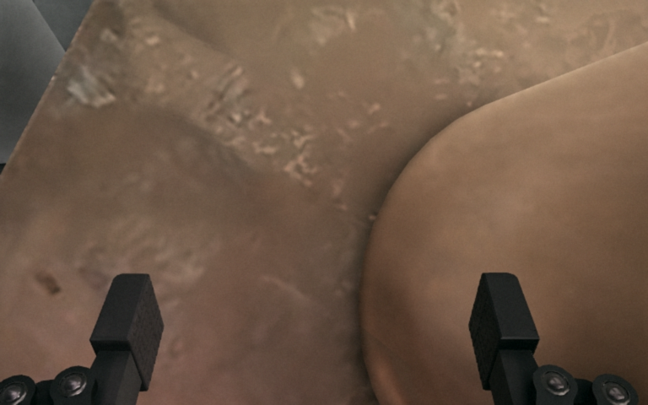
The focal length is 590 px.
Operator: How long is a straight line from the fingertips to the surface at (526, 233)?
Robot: 74 mm
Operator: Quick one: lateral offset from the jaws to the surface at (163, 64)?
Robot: left: 75 mm
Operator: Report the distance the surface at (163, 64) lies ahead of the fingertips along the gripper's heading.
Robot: 174 mm
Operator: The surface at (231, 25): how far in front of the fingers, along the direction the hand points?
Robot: 195 mm
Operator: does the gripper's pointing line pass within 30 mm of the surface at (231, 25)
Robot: no
